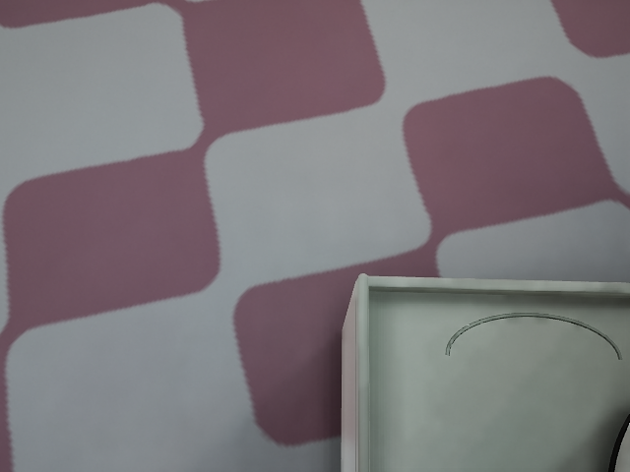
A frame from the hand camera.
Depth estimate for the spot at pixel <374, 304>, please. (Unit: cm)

20.9 cm

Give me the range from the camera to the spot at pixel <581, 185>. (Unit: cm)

30.0 cm

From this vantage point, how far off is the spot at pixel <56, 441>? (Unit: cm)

25.8 cm

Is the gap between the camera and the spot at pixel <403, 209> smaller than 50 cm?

yes

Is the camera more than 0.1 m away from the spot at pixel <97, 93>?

yes

